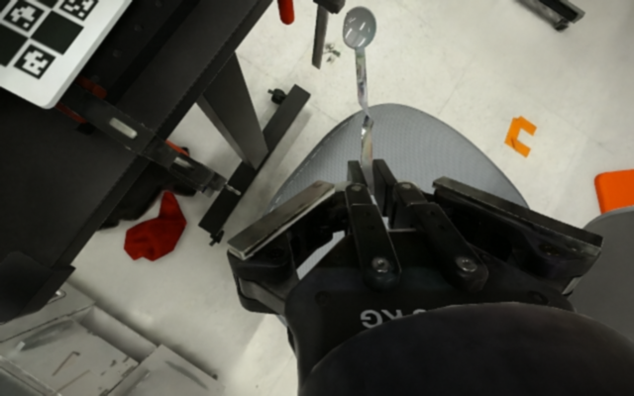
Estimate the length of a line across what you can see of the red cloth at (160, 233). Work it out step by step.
Physical size ≈ 14.3 cm
Endpoints: (146, 220), (174, 247)
Size in the image = √((174 - 146)² + (247 - 220)²) = 39 px
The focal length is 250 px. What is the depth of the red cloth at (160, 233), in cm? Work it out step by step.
Depth = focal length · physical size / size in the image = 250 · 14.3 / 39 = 91.7 cm
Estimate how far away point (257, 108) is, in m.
1.002
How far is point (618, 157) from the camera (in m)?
1.155
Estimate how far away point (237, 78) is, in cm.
41.4
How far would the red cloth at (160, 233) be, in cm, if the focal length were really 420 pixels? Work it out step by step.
Depth = focal length · physical size / size in the image = 420 · 14.3 / 39 = 154.0 cm
